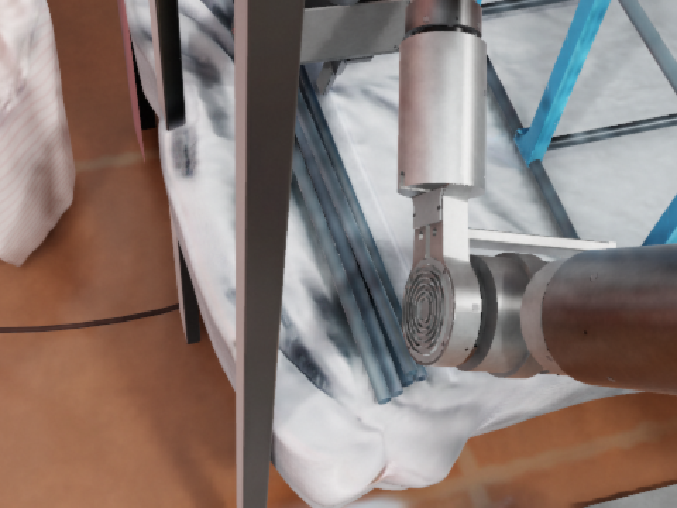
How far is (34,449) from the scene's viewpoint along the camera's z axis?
127.9 centimetres

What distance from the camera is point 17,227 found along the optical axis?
4.164 feet

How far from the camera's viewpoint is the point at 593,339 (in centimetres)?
55.2

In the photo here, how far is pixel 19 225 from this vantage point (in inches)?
49.98

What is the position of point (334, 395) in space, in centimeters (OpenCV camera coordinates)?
(-0.3, 11.9, 85.6)

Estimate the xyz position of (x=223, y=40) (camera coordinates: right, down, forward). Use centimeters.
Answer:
(-11.9, -22.1, 105.1)

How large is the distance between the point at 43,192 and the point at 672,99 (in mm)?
778

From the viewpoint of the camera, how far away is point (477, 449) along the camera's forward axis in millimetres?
1330

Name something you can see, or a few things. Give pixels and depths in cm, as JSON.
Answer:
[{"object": "dark cord", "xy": [158, 312], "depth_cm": 138.7}, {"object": "rod", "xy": [364, 258], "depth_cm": 90.2}]

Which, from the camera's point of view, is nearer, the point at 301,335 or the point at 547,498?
the point at 301,335

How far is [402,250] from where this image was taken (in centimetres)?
94.8

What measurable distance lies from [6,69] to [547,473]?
0.83 metres

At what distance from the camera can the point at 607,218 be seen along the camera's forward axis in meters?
0.99

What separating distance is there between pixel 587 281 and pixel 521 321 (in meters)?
0.07

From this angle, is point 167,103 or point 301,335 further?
point 167,103

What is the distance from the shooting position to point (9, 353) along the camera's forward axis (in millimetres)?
1344

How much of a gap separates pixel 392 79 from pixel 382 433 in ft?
1.28

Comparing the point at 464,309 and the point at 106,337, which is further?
the point at 106,337
